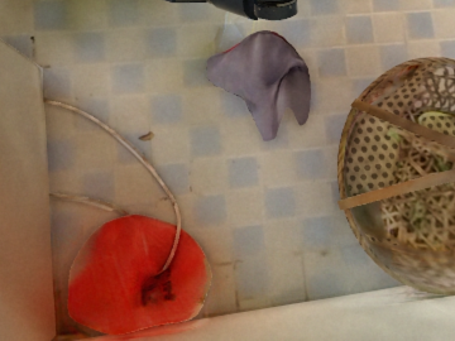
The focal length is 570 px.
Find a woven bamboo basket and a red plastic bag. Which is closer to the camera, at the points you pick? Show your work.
Woven bamboo basket: pixel (442, 193), depth ≈ 127.0 cm
Red plastic bag: pixel (132, 265), depth ≈ 109.2 cm
Compare the depths: 109.2 < 127.0
Answer: red plastic bag
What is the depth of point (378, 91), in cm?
122.7
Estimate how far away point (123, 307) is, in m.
1.085
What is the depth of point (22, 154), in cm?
99.5
